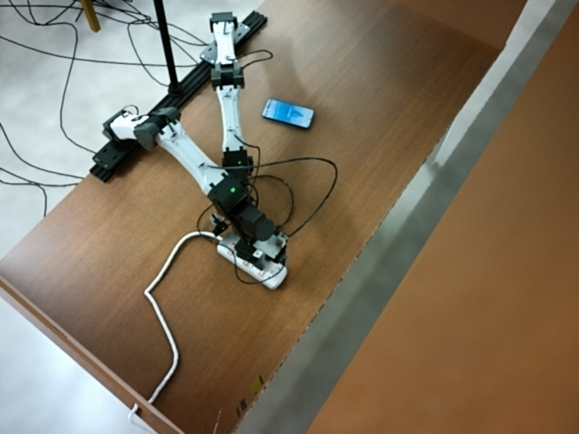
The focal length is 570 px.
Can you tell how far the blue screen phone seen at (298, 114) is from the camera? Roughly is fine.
1.8 meters or so.
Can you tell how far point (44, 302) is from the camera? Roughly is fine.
1.5 meters or so.
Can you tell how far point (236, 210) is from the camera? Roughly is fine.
1.4 meters or so.
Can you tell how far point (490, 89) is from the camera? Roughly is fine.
2.9 meters or so.
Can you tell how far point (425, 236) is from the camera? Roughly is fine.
2.5 meters or so.
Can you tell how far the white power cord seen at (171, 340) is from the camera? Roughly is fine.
1.5 meters or so.
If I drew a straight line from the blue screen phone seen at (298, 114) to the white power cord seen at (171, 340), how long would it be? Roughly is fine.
They're about 0.8 meters apart.
